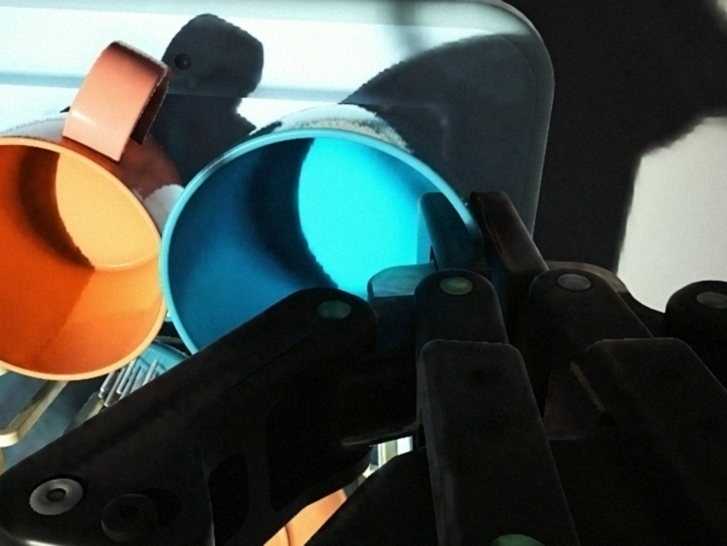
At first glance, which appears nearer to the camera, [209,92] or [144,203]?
[144,203]

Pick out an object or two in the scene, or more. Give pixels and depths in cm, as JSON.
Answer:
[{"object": "mug", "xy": [66, 250], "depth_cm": 22.8}]

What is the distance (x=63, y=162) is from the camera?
0.216 metres

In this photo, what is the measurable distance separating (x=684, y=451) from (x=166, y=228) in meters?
0.094

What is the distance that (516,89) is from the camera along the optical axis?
20.6 centimetres

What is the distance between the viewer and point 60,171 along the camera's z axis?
0.217m

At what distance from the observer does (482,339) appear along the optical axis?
0.380 ft

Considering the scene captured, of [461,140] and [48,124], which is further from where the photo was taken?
[461,140]

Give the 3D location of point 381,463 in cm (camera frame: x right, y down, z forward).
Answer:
(0.6, 6.3, 29.3)

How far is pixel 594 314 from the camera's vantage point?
4.78 inches

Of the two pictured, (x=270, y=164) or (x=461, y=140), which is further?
(x=461, y=140)

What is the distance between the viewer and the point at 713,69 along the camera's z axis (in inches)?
11.87

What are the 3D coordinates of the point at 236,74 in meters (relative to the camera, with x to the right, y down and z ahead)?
(-0.030, -0.047, 0.209)

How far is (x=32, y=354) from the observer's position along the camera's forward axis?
0.664 feet

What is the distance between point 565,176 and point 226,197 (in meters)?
0.176

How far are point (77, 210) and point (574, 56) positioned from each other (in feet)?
0.573

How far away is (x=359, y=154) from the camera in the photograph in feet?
0.600

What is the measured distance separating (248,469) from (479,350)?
0.105 feet
